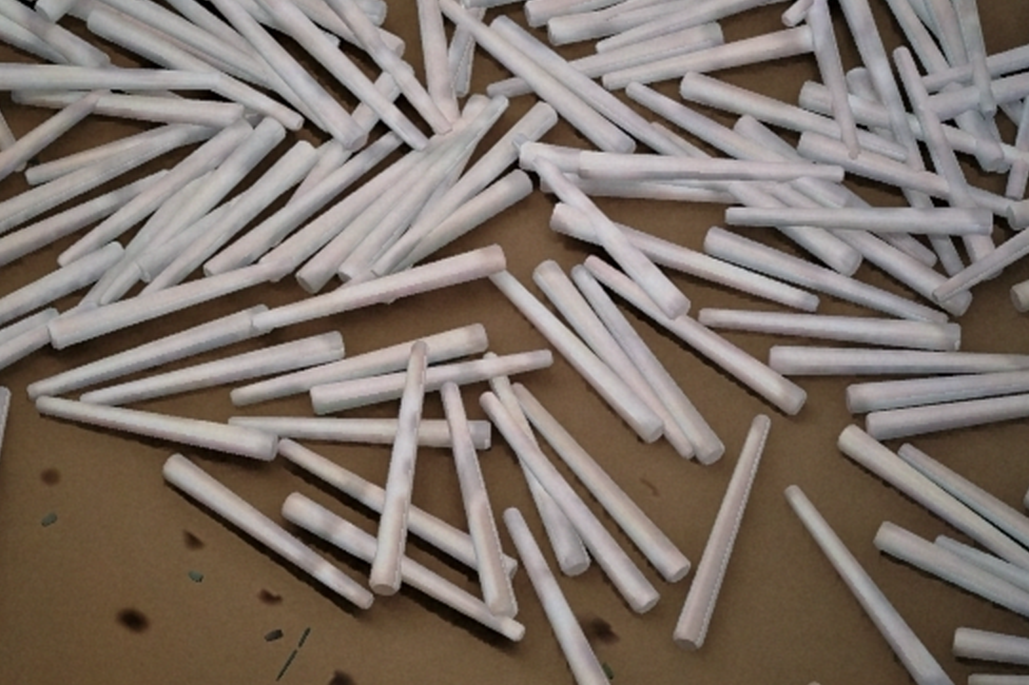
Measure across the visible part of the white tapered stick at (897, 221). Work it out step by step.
True span ~ 5.3 cm
Edges: (726, 221), (992, 221)
Apparent span = 992 - 726 = 266 px
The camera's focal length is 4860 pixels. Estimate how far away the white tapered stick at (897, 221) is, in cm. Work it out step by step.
Distance = focal length * true span / apparent span = 4860 * 5.3 / 266 = 96.8 cm
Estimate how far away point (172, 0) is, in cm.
100.2
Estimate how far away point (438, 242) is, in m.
0.971
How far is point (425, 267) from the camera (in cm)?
96.3
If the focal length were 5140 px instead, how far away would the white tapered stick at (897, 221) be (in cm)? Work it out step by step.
Distance = focal length * true span / apparent span = 5140 * 5.3 / 266 = 102.4 cm
